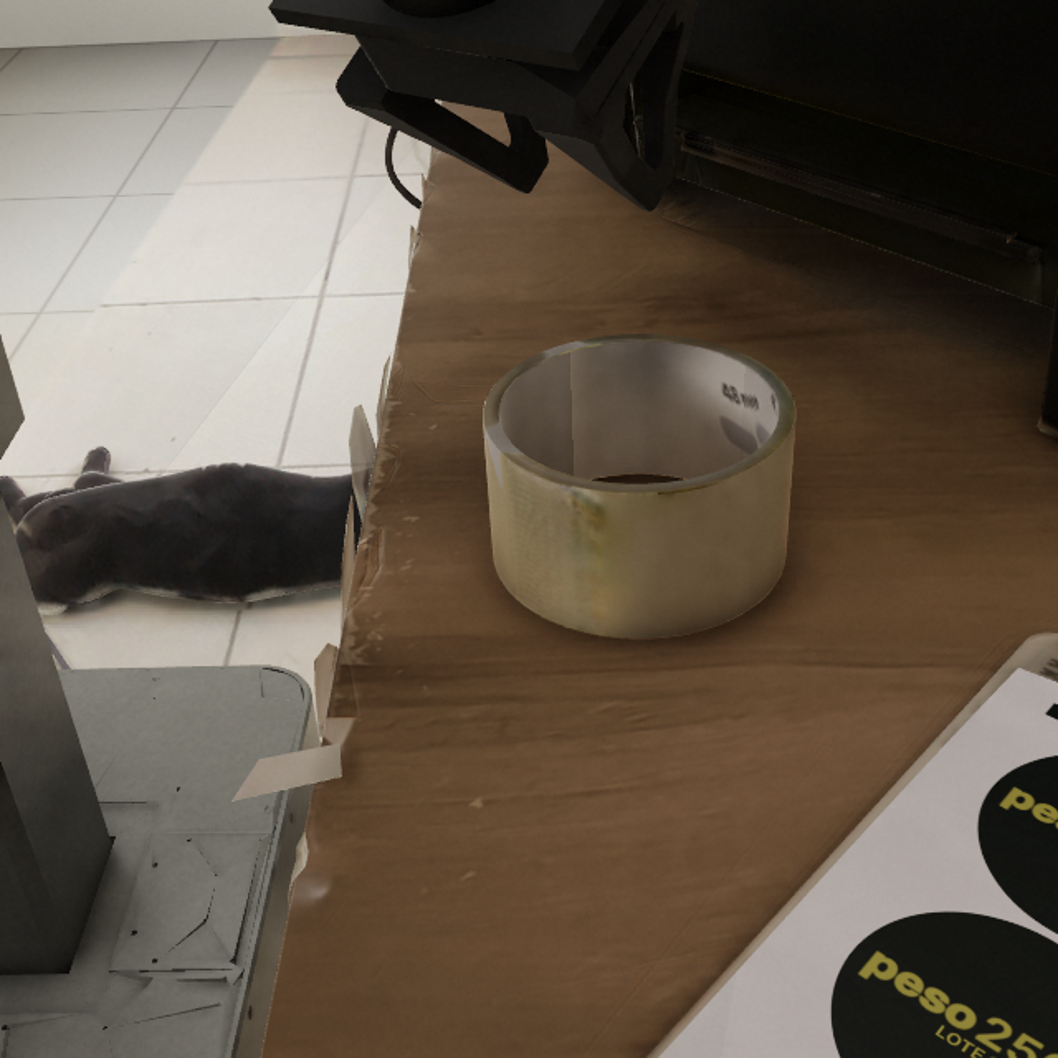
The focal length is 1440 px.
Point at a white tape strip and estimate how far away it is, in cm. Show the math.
Pixel: (271, 776)
Edge pixels: (244, 780), (340, 759)
Span in the image = √((340 − 244)² + (780 − 759)²) = 98 px
Real span ≈ 2.4 cm
Distance from the camera = focal length × real span / span in the image = 1440 × 2.4 / 98 = 35.3 cm
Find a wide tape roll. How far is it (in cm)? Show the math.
Pixel: (541, 475)
Edge pixels: (488, 486), (791, 486)
Span in the image = 791 − 488 = 303 px
Real span ≈ 8.5 cm
Distance from the camera = focal length × real span / span in the image = 1440 × 8.5 / 303 = 40.4 cm
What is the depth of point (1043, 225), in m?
0.516
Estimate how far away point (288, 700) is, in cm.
117.1
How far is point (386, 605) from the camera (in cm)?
42.3
